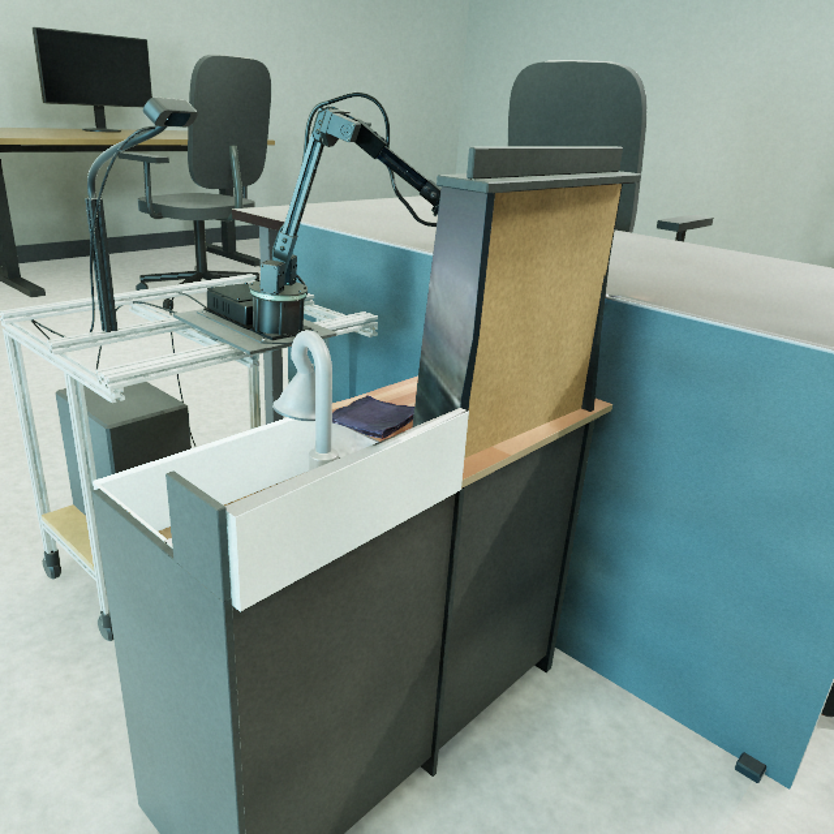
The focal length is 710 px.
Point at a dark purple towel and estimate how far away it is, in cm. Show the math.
Pixel: (370, 413)
Endpoints: (339, 408), (405, 425)
Size in pixels = √((405 - 339)² + (425 - 408)²) = 68 px
True size ≈ 10.8 cm
Depth = focal length × true size / size in pixels = 710 × 10.8 / 68 = 112.8 cm
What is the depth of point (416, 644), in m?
0.967
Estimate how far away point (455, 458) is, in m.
0.873
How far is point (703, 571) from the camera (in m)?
1.146
